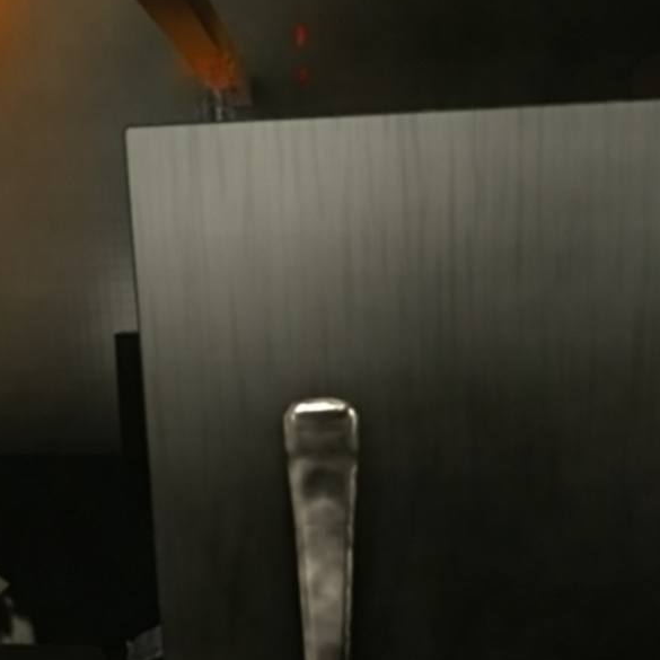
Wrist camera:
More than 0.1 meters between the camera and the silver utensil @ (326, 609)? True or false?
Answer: True.
